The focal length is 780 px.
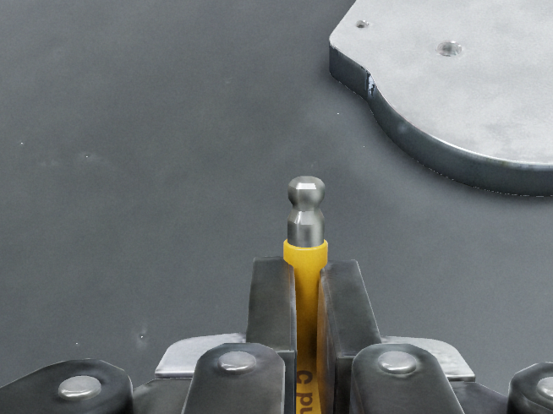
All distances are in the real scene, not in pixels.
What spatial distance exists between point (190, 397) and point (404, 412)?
24mm

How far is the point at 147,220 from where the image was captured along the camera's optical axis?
1.141 ft

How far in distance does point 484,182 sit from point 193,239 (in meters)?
0.131

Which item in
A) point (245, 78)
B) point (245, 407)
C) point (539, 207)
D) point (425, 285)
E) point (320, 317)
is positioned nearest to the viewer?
point (245, 407)

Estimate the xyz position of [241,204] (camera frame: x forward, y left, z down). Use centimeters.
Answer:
(35.1, 1.6, -0.1)

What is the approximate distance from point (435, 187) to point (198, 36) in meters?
0.167

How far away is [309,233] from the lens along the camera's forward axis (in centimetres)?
13.2

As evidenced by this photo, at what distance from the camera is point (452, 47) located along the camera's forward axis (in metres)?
0.390

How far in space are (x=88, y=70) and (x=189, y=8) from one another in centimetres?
7.4

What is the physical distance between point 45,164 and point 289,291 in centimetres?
27.8

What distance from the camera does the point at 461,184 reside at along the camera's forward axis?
13.86 inches

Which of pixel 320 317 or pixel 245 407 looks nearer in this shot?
pixel 245 407

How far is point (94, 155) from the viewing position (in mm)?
377

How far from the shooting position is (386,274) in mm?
321

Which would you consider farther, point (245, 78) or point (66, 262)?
point (245, 78)

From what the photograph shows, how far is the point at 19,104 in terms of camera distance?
405mm

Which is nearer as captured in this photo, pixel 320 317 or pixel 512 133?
pixel 320 317

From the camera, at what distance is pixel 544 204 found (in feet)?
1.121

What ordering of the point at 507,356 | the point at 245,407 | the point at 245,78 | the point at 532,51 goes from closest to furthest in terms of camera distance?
the point at 245,407
the point at 507,356
the point at 532,51
the point at 245,78

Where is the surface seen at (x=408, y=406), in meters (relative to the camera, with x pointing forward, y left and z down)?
(0.088, -0.015, 0.023)

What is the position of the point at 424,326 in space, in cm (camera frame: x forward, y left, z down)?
(30.4, -5.7, 4.7)

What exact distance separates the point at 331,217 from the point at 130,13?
0.639 feet

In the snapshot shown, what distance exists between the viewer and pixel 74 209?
1.163ft
